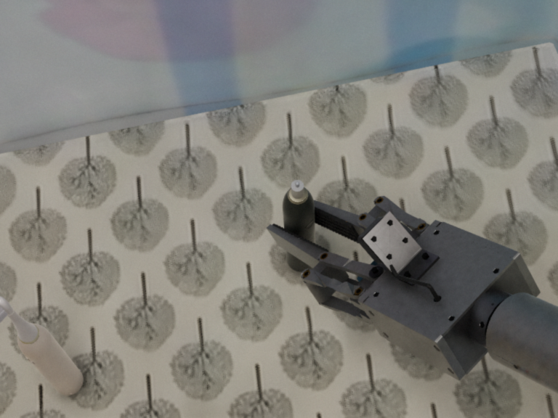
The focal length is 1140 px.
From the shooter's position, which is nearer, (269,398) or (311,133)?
(269,398)

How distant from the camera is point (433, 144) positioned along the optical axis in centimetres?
100.2

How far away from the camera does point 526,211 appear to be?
974 millimetres

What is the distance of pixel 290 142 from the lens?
1.008 metres

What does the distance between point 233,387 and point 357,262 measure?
0.189 metres

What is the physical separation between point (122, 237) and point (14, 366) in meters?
0.140

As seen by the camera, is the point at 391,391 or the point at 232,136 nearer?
the point at 391,391

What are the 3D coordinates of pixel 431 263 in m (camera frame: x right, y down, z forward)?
(0.100, 0.036, 0.749)

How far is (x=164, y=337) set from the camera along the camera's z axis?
3.090 feet

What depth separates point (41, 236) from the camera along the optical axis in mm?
981

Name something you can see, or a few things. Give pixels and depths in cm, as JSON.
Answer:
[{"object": "pale toothbrush", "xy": [69, 374], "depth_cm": 88.7}, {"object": "black toothbrush", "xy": [300, 204], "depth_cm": 83.3}]

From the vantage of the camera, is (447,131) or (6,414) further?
(447,131)

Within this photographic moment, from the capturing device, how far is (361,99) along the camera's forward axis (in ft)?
3.354

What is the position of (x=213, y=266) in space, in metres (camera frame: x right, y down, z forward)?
(-0.055, 0.049, 0.965)

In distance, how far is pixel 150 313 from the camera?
950 mm

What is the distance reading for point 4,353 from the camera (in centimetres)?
94.2

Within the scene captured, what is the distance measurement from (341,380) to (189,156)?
24.2 centimetres

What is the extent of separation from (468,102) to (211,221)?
25.4cm
